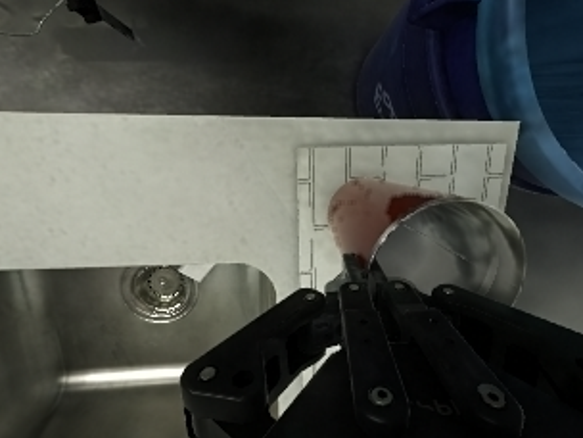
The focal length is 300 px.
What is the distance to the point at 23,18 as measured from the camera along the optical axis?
3.367 feet

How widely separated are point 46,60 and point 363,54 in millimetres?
1089

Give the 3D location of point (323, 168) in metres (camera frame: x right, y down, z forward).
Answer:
(0.035, -0.051, 0.295)

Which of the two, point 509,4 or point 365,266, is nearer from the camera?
point 365,266

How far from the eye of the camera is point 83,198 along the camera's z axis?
0.30 metres

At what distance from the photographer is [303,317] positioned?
0.11 m

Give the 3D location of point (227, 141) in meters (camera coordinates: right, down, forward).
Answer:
(-0.059, -0.076, 0.292)

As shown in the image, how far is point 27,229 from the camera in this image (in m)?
0.31

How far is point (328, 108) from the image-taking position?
111.3 cm

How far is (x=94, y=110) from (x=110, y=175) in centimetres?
101.3

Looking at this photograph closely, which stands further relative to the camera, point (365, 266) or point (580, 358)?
point (365, 266)

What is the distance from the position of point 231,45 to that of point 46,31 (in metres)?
0.60

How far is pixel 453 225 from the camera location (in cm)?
19.5

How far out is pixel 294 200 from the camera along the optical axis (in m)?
0.31

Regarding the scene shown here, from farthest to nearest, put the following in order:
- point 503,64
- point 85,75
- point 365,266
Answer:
point 85,75 > point 503,64 > point 365,266

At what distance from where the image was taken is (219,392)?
0.08m

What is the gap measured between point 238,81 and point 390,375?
116.4 cm

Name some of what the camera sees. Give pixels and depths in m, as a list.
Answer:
- sink drain strainer (162,291): 0.531 m
